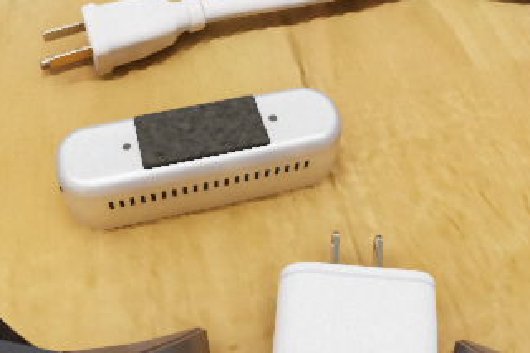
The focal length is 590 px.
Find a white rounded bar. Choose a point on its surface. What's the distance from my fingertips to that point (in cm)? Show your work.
Where the fingertips would meet: pixel (330, 349), depth: about 14.9 cm
White rounded bar: pixel (103, 168), depth: about 15.9 cm
Forward = object depth - fingertip depth = 15.9 - 14.9 = 1.0 cm
Right of the fingertips: about -6.4 cm
Down from the fingertips: about -4.8 cm
Distance = sqrt(forward^2 + right^2 + down^2) = sqrt(1.0^2 + (-6.4)^2 + (-4.8)^2) = 8.1 cm
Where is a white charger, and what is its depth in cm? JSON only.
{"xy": [328, 328], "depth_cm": 13.8}
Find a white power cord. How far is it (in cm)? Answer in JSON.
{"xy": [118, 20], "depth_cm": 20.5}
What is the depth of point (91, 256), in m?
0.167
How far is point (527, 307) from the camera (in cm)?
17.6
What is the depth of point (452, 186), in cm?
20.3
